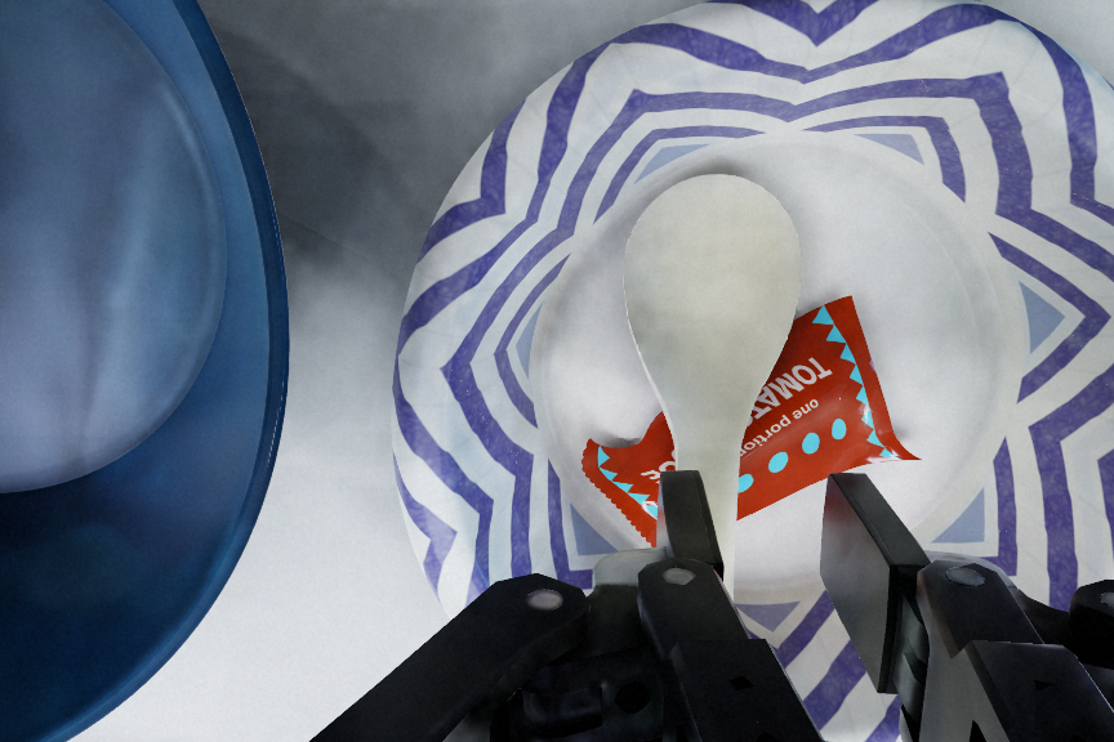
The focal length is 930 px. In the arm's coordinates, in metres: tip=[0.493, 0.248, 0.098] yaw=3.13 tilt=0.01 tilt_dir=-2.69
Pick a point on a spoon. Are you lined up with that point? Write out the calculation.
Spoon: at (717, 303)
Going straight down, the gripper lands at: (735, 470)
Error right in the picture ≈ -0.004 m
Error up in the picture ≈ 0.035 m
Picture right, in the arm's axes = (cos(yaw), sin(yaw)) = (cos(3.13), sin(3.13)) = (-1.000, 0.012)
Picture up, in the arm's axes = (-sin(yaw), cos(yaw)) = (-0.012, -1.000)
Move = error right * picture right + error up * picture up = -0.004 * (-1.000, 0.012) + 0.035 * (-0.012, -1.000) = (0.004, -0.035) m
New position = tip + move = (0.493, 0.248) + (0.004, -0.035) = (0.497, 0.213) m
Distance to move = sqrt(0.004^2 + (-0.035)^2) = 0.035 m
Lined up (within 0.02 m)? 0.035 >= 0.02, so no
